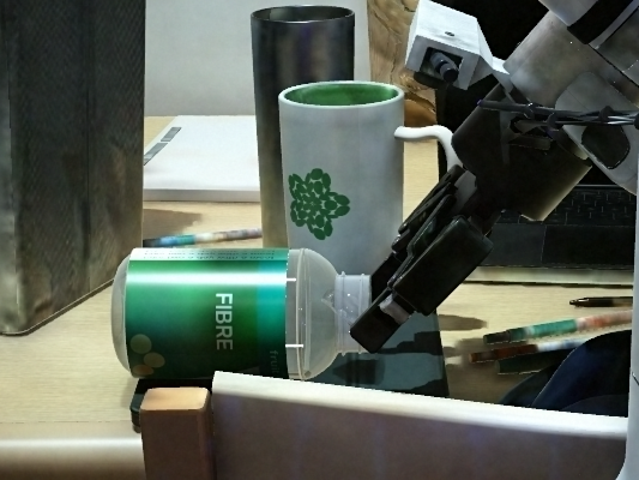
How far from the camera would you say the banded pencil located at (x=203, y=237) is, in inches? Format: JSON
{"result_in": 55.8}
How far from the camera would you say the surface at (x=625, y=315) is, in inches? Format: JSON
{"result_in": 47.5}
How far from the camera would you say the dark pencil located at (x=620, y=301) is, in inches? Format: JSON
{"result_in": 48.9}
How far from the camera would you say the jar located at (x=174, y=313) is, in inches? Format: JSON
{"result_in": 41.3}
